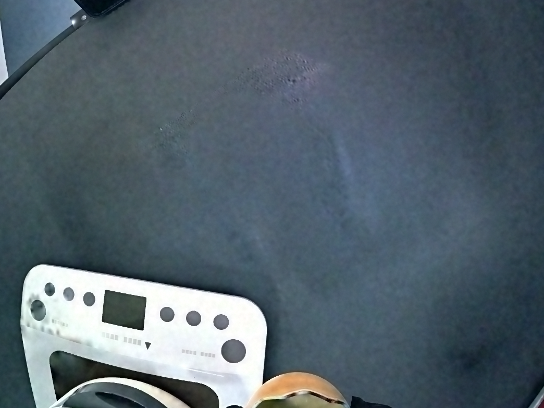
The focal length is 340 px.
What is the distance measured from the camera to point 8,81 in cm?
19.5

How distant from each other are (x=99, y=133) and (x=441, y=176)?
219mm

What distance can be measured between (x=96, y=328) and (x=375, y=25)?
25.3cm

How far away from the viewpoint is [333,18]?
19.1 centimetres

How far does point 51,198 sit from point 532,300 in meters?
0.358

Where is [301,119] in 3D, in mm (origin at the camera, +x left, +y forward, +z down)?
(-17, 194, -50)

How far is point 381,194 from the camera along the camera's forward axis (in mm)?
196

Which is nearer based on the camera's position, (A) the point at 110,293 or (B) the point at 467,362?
(A) the point at 110,293

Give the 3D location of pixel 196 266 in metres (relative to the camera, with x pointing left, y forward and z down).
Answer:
(0.045, 0.200, 0.037)

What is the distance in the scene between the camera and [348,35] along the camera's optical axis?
191mm

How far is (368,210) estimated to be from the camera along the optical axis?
197mm

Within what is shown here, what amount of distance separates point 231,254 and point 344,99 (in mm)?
114

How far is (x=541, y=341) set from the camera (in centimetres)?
20.2

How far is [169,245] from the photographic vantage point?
7.84 inches

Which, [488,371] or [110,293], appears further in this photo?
[488,371]

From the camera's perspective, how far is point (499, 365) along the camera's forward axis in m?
0.203

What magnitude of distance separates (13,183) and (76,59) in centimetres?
10.0

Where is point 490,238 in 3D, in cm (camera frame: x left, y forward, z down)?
(-14.8, 19.7, 2.4)

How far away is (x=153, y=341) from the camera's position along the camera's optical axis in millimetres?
170

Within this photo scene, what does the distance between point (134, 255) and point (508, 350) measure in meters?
0.282
